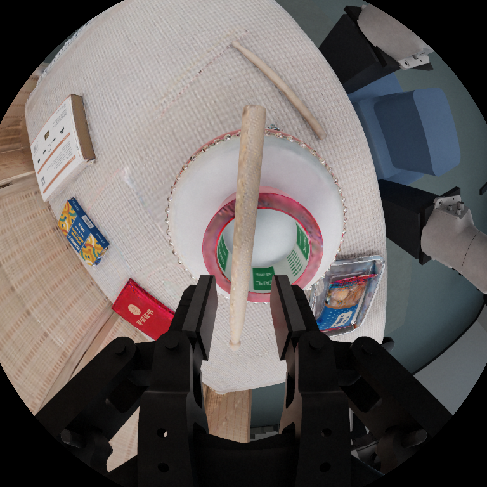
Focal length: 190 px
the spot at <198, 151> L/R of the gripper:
left
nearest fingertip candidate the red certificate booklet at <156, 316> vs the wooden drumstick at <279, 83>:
the wooden drumstick
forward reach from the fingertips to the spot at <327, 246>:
11.2 cm
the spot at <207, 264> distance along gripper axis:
6.5 cm
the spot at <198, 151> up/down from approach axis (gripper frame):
up by 7.3 cm
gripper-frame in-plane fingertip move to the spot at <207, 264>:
left by 3.1 cm, then down by 2.2 cm
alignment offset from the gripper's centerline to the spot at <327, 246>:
right by 9.9 cm, then down by 3.0 cm
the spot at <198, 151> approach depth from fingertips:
13.9 cm
